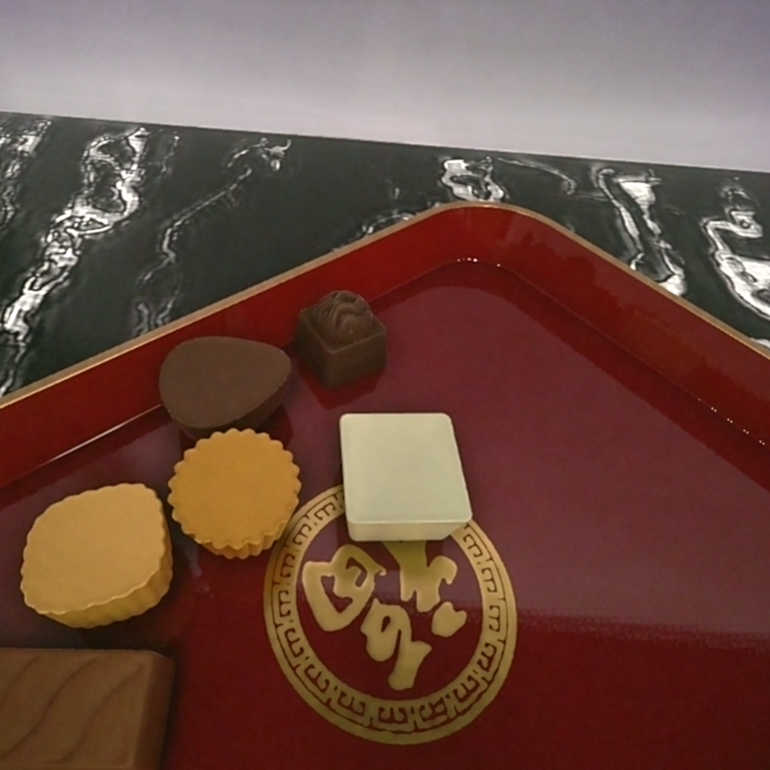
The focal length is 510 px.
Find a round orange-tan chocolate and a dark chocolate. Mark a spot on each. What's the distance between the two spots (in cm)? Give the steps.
Round orange-tan chocolate: at (225, 500), depth ~ 10.8 cm
Dark chocolate: at (327, 333), depth ~ 14.2 cm
Gap in the image plane ~ 4.5 cm
Depth gap = 14.2 - 10.8 = 3.4 cm
Total distance = sqrt(gap in the image plane**2 + depth gap**2) = sqrt(4.5**2 + 3.4**2) = 5.6 cm
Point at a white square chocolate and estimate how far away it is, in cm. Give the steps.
Pixel: (400, 487)
Edge pixels: (402, 414), (410, 540)
Size in the image = sqrt((410 - 402)**2 + (540 - 414)**2) = 126 px
Physical size ~ 3.0 cm
Depth = focal length * physical size / size in the image = 510 * 3.0 / 126 = 12.1 cm
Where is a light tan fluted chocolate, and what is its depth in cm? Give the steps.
Pixel: (130, 563)
Edge pixels: (78, 495), (110, 623)
Size in the image = sqrt((110 - 78)**2 + (623 - 495)**2) = 132 px
Physical size ~ 2.7 cm
Depth = focal length * physical size / size in the image = 510 * 2.7 / 132 = 10.4 cm
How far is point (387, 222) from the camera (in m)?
0.210
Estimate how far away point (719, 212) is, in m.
0.221
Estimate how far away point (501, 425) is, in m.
0.144
